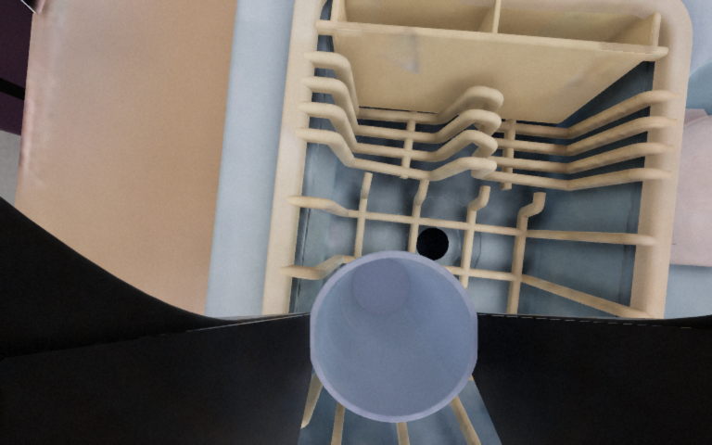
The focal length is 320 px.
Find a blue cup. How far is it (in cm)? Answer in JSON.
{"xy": [398, 308], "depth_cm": 15.6}
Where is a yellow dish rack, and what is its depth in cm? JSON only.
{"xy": [463, 77], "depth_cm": 12.3}
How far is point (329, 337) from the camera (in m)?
0.105
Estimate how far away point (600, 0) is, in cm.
10.5
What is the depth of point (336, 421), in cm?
12.9
